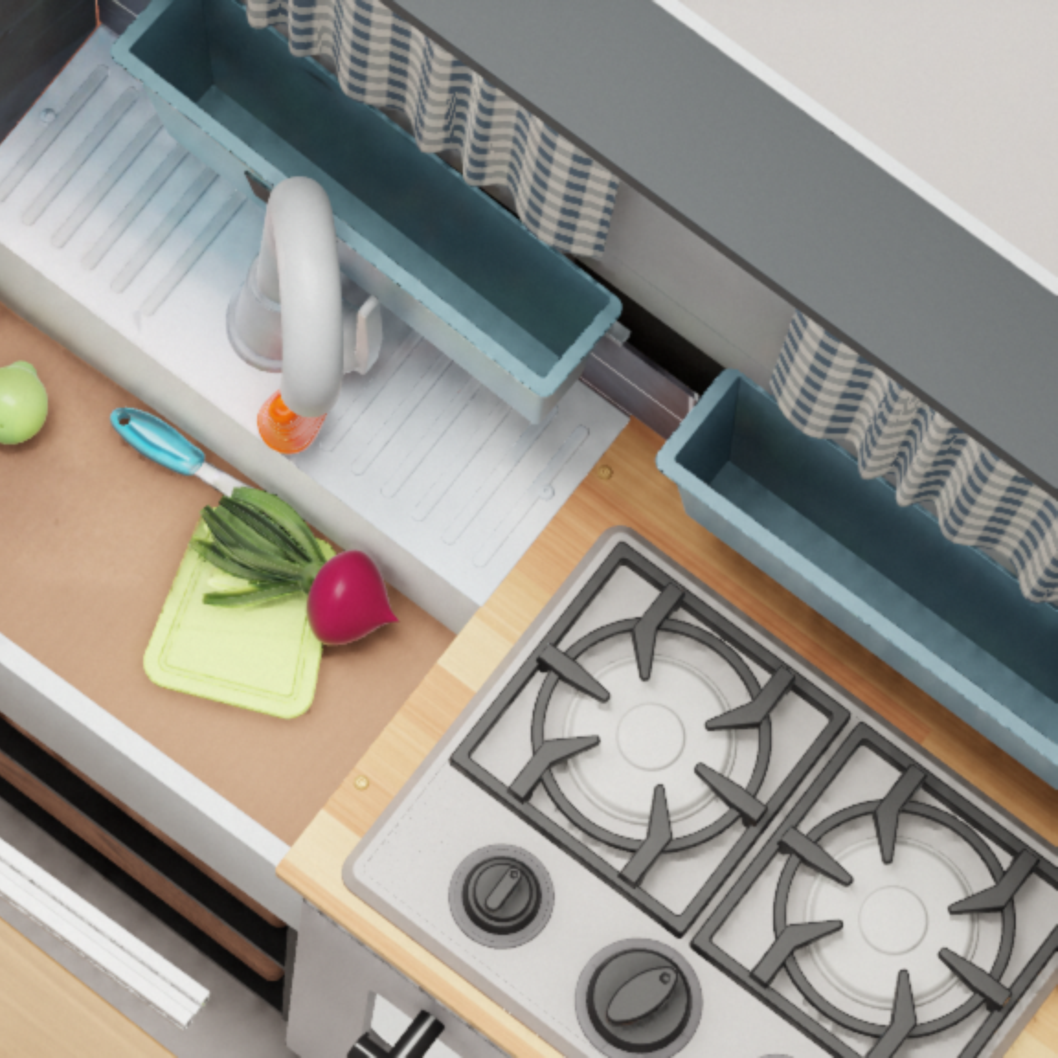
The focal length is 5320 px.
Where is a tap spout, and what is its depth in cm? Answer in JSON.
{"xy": [307, 280], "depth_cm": 230.6}
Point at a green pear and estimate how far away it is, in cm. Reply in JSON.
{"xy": [15, 401], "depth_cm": 259.6}
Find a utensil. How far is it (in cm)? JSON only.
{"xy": [158, 439], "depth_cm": 260.7}
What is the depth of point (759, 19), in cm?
313.5
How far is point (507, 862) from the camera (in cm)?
245.2
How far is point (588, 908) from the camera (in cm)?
245.8
